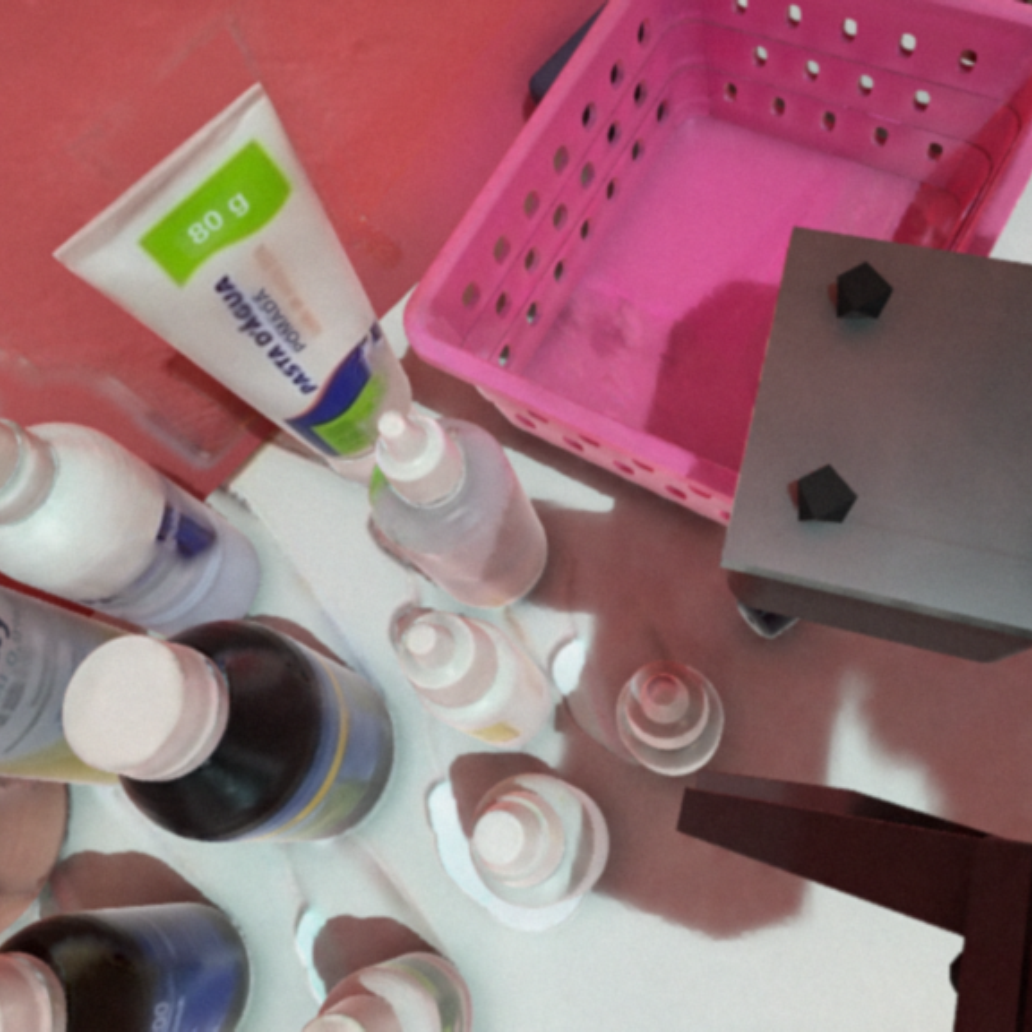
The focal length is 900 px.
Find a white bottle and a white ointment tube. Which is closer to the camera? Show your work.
White bottle: pixel (147, 533), depth ~ 22.8 cm
White ointment tube: pixel (199, 249), depth ~ 19.3 cm
Comparison: 19.3 < 22.8
Closer: white ointment tube
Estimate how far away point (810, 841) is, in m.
0.106
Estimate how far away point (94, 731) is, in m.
0.177
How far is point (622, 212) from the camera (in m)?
0.304
